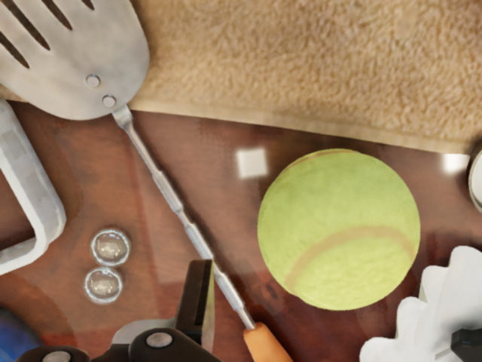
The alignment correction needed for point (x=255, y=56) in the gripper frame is 32mm left and 52mm up.
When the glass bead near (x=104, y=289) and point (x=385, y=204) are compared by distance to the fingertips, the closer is point (x=385, y=204).
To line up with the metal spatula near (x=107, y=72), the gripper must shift left.
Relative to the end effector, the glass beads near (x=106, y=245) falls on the left.
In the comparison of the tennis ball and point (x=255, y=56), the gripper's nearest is the tennis ball.
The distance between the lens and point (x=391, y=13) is 231mm.
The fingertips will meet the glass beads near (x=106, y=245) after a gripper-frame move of 99mm left, 32mm down and 85mm forward.
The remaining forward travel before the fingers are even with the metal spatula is 85mm.
